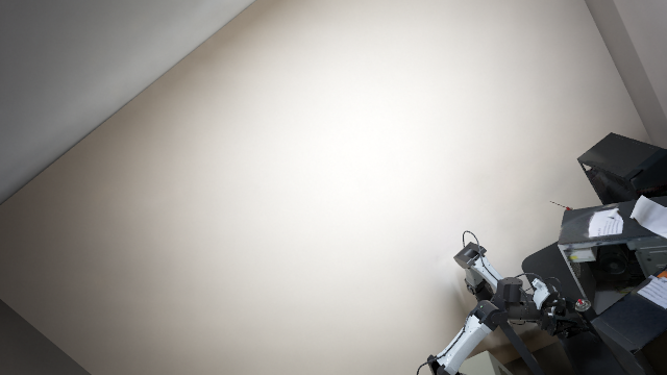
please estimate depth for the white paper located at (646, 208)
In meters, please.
Around 1.55 m.
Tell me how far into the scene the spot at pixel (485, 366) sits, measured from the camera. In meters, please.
Around 2.25 m.
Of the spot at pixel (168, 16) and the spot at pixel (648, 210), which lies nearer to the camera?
The spot at pixel (168, 16).
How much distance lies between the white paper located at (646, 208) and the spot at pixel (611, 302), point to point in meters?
Around 0.41 m.
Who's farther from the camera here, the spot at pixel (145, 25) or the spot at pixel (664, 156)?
The spot at pixel (664, 156).
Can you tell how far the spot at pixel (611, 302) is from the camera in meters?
Around 1.77 m.
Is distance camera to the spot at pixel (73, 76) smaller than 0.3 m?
Nope.
